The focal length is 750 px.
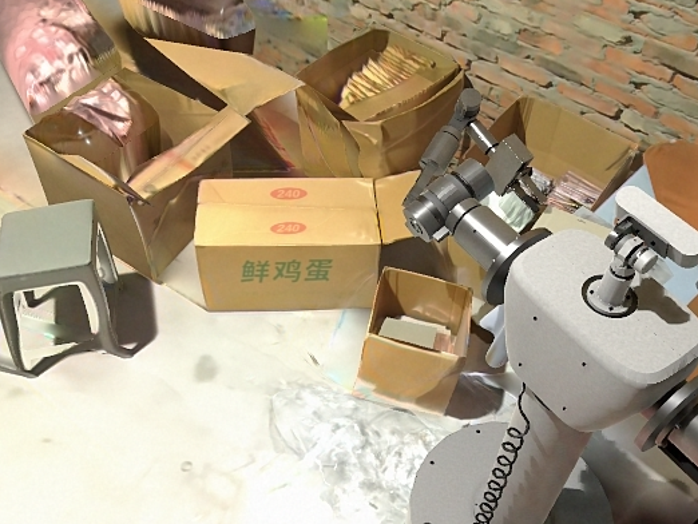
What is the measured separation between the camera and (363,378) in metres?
2.297

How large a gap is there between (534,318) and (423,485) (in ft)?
2.712

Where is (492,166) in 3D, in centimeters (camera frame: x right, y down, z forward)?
(38.5, -25.6, 200.0)

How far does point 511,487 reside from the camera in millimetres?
1631

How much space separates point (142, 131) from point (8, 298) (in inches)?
32.10

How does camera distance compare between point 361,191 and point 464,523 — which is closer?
point 464,523

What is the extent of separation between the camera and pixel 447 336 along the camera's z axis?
242.5cm

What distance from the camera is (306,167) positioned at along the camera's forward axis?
3.024 m

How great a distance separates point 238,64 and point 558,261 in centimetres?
183.5

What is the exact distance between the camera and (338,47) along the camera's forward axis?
9.078 ft

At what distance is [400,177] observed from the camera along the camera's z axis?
257.8 centimetres

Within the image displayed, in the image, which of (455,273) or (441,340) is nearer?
(441,340)

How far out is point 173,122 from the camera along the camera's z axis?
292.8 cm

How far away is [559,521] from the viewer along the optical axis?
72.79 inches

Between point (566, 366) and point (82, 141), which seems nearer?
point (566, 366)

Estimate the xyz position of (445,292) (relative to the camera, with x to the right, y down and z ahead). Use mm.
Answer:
(305, 95, 2346)

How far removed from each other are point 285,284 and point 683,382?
152.6cm
